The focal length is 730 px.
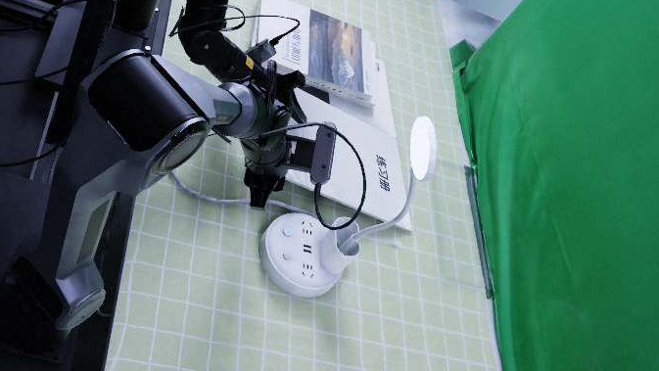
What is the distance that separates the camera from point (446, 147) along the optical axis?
146.3 cm

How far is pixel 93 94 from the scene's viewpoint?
23.62 inches

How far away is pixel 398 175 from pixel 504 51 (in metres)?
0.370

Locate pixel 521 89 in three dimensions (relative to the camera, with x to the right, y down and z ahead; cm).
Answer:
(36.6, -18.3, 139.3)

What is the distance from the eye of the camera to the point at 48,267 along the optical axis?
731 mm

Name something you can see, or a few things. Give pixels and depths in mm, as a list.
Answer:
- lamp cord (174, 174): 1110 mm
- white book (339, 93): 1382 mm
- white desk lamp (303, 249): 1112 mm

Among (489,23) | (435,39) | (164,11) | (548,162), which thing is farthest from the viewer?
(164,11)

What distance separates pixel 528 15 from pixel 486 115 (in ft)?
0.692

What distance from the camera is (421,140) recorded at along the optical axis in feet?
3.025

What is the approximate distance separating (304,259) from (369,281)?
13.5 cm

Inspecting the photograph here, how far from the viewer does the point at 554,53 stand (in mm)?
1327

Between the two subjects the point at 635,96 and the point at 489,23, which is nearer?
the point at 635,96

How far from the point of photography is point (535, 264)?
1.219 m

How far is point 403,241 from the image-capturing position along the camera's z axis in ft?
4.141

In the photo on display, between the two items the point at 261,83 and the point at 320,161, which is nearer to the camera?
the point at 320,161

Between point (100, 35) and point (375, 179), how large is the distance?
54.7cm

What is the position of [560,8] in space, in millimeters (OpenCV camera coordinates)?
(425, -326, 1345)

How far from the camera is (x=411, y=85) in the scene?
5.014 feet
